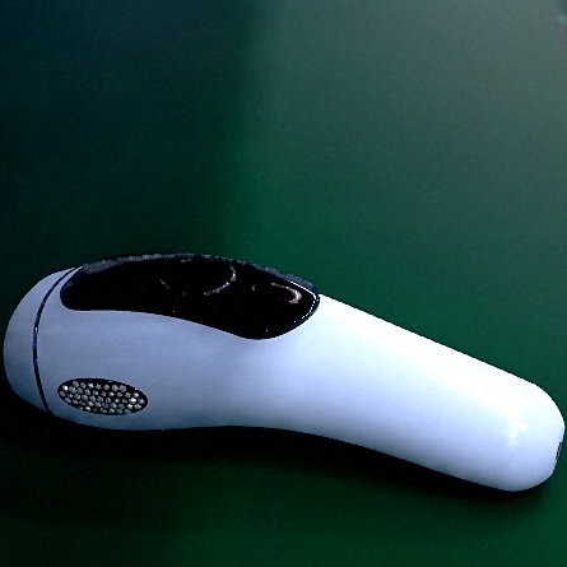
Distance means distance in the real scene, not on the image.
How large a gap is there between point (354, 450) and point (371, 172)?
226mm

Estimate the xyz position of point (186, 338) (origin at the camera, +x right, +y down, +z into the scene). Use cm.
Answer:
(-3.2, 1.8, 50.8)

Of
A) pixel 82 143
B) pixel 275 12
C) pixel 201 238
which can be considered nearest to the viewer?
pixel 201 238

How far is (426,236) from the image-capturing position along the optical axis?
0.67 m

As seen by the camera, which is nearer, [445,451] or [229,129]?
[445,451]

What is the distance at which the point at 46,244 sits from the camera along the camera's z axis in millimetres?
679

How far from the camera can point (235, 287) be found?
0.52 metres

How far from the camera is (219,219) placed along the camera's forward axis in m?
0.69

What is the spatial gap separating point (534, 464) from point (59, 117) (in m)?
0.39

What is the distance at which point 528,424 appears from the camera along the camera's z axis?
494 millimetres

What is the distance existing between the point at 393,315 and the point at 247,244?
88 millimetres

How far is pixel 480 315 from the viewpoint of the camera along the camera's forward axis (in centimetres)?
61.4

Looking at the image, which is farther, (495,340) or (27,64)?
(27,64)

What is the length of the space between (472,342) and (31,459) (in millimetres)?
176

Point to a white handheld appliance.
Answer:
[131, 314]

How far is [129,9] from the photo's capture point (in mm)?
945

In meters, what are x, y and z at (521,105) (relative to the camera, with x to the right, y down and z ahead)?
(0.123, -0.092, 0.798)

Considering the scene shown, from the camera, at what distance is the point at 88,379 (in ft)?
1.69
